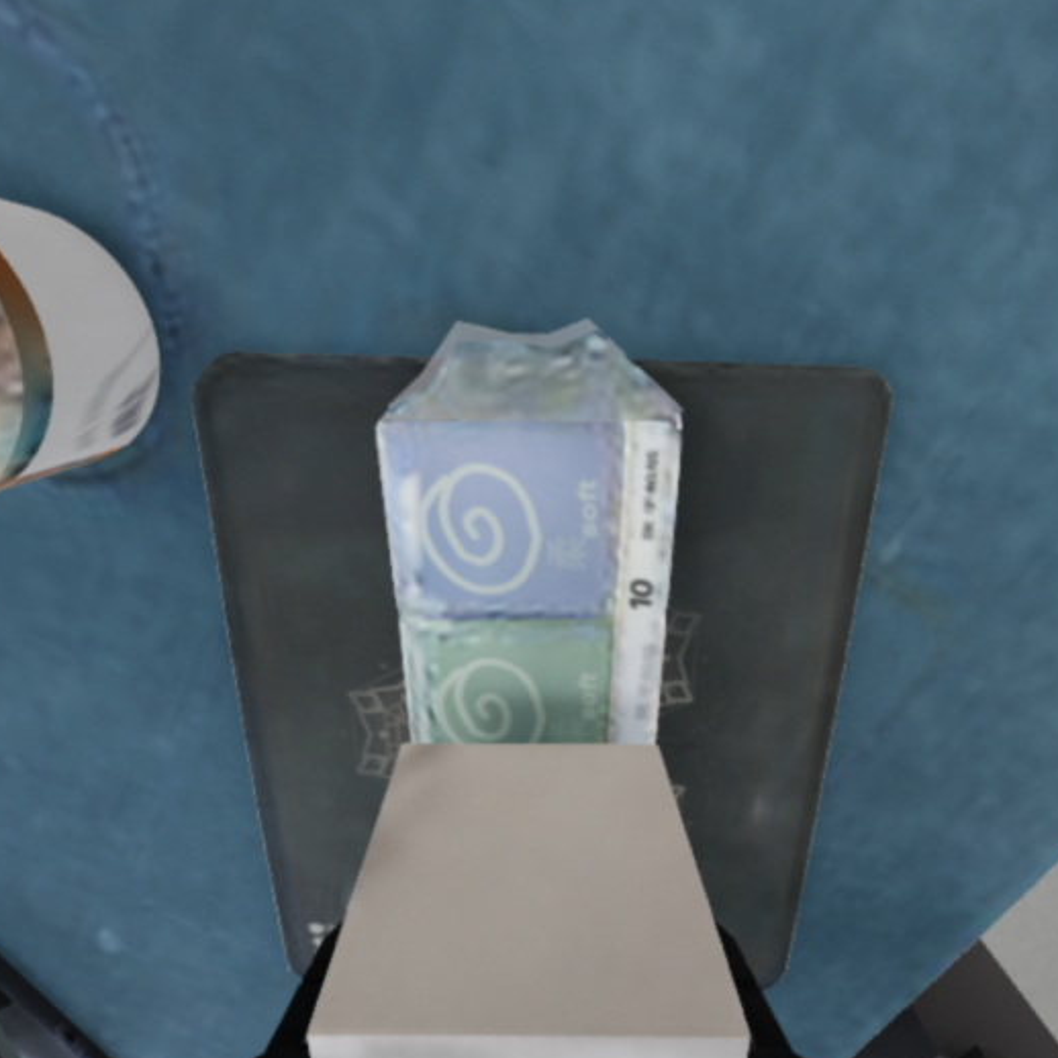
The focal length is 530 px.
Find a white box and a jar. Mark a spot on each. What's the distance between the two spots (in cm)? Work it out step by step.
White box: pixel (530, 1022), depth ≈ 7.2 cm
Jar: pixel (74, 382), depth ≈ 14.0 cm
Offset in the image plane ≈ 15.7 cm
Depth offset = 14.0 - 7.2 = 6.8 cm
Total distance = √(offset in the image plane² + depth offset²) = √(15.7² + 6.8²) = 17.1 cm
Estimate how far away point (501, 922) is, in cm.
8.5
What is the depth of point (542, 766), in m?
0.116
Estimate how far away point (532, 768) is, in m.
0.115
